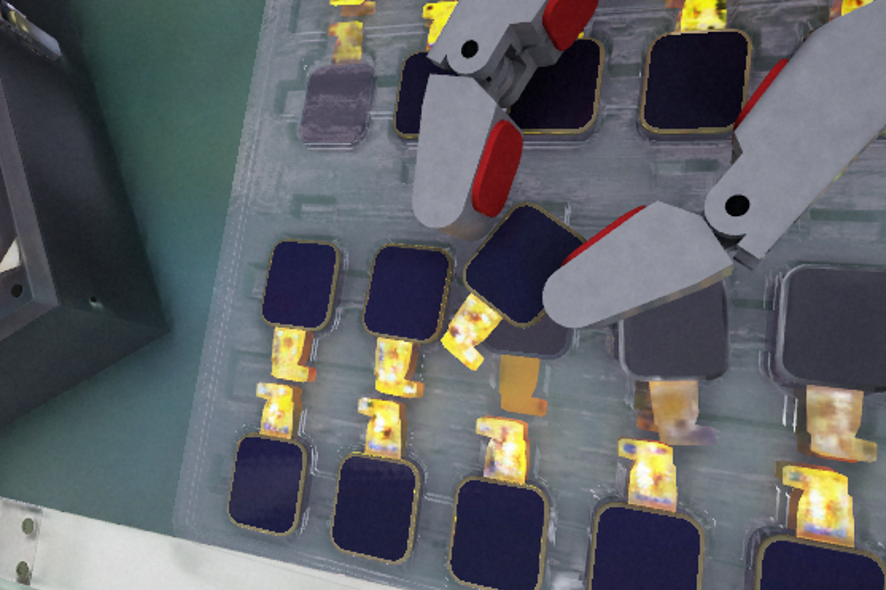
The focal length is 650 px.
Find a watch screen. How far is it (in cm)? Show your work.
Location: (501, 517)
Endpoints: (453, 502), (550, 513)
Size in the image = sqrt((550 - 453)**2 + (513 - 502)**2) = 98 px
True size ~ 3.5 cm
Depth = focal length * true size / size in the image = 650 * 3.5 / 98 = 23.2 cm
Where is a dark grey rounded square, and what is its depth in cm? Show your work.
Location: (834, 366)
Endpoints: (830, 265), (830, 456)
Size in the image = 456 - 265 = 191 px
True size ~ 6.2 cm
Depth = focal length * true size / size in the image = 650 * 6.2 / 191 = 21.1 cm
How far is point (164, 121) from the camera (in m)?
0.345
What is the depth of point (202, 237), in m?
0.324
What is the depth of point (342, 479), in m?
0.262
